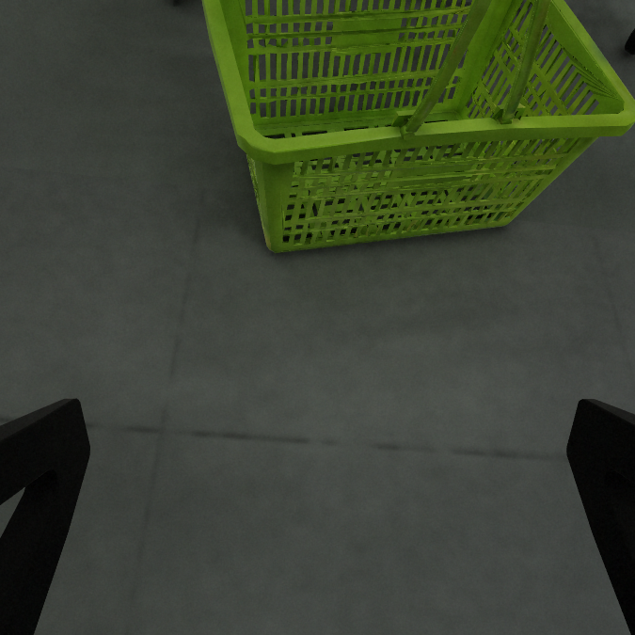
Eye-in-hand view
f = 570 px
Determine whether the green basket @ column 488, row 32 is located at a distance greater than 30 centimeters from the camera.
Yes.
Determine whether point column 132, row 503 is located at a distance greater than 90 centimeters from the camera.
No.
Determine whether point column 118, row 366 is located at a distance greater than 100 centimeters from the camera.
No.
Determine whether point column 495, row 449 is located at a distance greater than 100 centimeters from the camera.
No.
Determine whether point column 547, row 135 is located at a distance greater than 20 centimeters from the camera.
Yes.
Determine whether point column 505, row 517 is located at a distance greater than 90 centimeters from the camera.
No.
Please verify whether the lens is less than 70 centimeters from point column 395, row 468.
Yes.
Not the pixel distance, the real one: how far is point column 505, row 517 from the green basket @ column 488, row 32 in centimeters?
52.1
